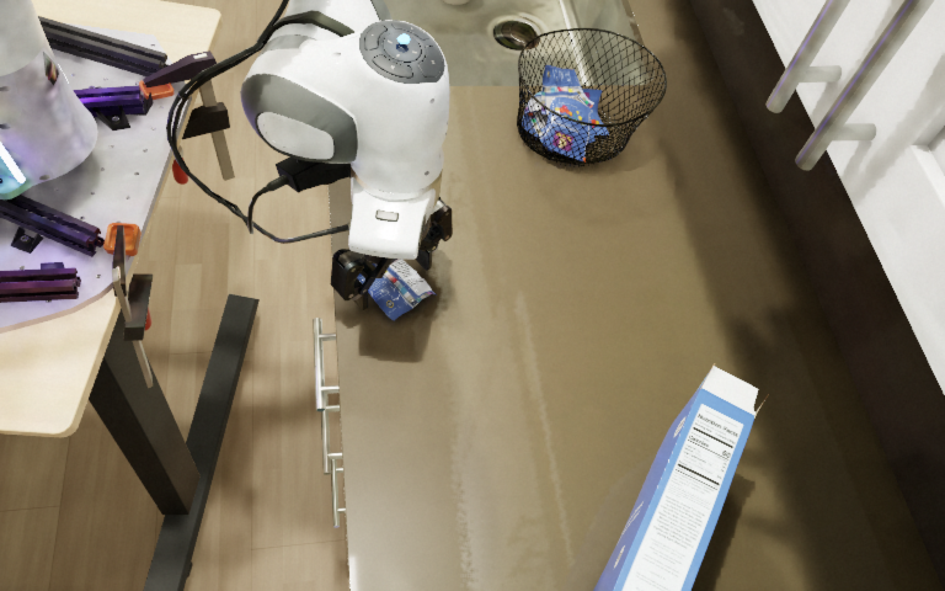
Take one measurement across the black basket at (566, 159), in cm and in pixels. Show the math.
Actual size ≈ 18.6 cm
Opposite edges: (519, 96), (661, 99)
Size in the image = √((661 − 519)² + (99 − 96)²) = 142 px
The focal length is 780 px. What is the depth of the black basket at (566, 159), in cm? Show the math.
Distance from the camera = focal length × actual size / size in the image = 780 × 18.6 / 142 = 102.2 cm
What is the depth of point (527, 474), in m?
0.82
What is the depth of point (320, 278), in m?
1.99
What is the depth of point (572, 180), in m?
1.05
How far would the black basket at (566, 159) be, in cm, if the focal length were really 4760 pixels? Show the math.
Distance from the camera = focal length × actual size / size in the image = 4760 × 18.6 / 142 = 623.5 cm
